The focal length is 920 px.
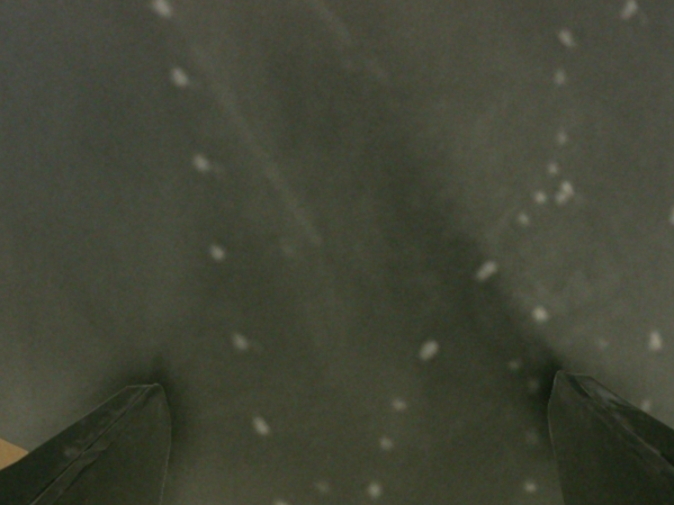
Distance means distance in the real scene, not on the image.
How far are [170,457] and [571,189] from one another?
8.0 centimetres

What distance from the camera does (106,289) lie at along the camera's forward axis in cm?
15.1

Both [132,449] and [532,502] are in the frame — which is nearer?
[132,449]

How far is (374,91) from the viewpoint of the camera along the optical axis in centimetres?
14.3

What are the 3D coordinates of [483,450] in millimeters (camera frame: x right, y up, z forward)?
(25, -33, 156)

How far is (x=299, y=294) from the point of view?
15.0 centimetres

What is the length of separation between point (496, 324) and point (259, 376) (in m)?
0.040

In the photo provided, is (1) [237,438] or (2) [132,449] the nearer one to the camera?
(2) [132,449]

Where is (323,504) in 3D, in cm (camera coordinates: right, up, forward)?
(-0.2, -4.3, 15.9)

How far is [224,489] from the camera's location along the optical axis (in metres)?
0.158

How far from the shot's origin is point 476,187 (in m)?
0.146

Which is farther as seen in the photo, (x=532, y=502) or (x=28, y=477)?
(x=532, y=502)

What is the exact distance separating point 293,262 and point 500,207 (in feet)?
0.112

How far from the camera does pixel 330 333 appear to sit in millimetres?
152

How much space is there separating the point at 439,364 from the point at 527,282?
0.020 m

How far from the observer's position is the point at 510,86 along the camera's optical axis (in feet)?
0.467

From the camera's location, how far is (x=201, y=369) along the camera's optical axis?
0.504 ft

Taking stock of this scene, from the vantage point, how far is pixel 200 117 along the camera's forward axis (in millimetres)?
144

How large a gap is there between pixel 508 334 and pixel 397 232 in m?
0.025

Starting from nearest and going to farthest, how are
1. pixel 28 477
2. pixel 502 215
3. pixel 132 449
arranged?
pixel 28 477 → pixel 132 449 → pixel 502 215

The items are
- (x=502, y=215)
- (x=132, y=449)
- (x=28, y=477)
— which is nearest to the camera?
(x=28, y=477)

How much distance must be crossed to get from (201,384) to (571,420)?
60mm

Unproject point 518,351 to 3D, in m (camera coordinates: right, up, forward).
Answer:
(0.030, -0.016, 0.152)
